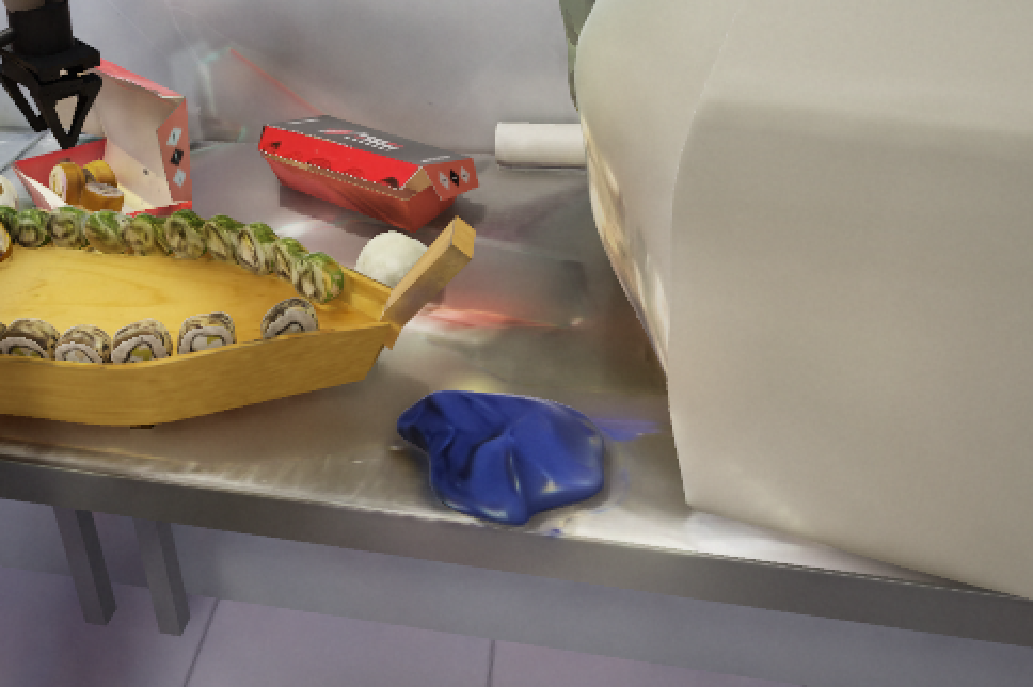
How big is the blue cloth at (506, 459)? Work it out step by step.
Physical span ≈ 13.1 cm
Endpoints: (422, 453), (603, 466)
Apparent span = sqrt((603 - 422)^2 + (466 - 453)^2) = 181 px
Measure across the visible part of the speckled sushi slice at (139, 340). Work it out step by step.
Physical span ≈ 4.2 cm
Endpoints: (113, 340), (172, 340)
Apparent span = 172 - 113 = 59 px
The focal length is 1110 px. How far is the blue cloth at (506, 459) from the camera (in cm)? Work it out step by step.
Distance = focal length * physical span / apparent span = 1110 * 13.1 / 181 = 80.3 cm
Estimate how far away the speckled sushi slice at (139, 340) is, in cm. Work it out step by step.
Distance = focal length * physical span / apparent span = 1110 * 4.2 / 59 = 79.0 cm
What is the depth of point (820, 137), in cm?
59.7
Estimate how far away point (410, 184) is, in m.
1.206
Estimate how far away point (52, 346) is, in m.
0.828
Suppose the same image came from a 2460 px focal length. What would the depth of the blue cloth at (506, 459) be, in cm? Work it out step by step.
Distance = focal length * physical span / apparent span = 2460 * 13.1 / 181 = 178.0 cm
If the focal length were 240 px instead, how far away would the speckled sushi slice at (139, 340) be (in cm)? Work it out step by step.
Distance = focal length * physical span / apparent span = 240 * 4.2 / 59 = 17.1 cm
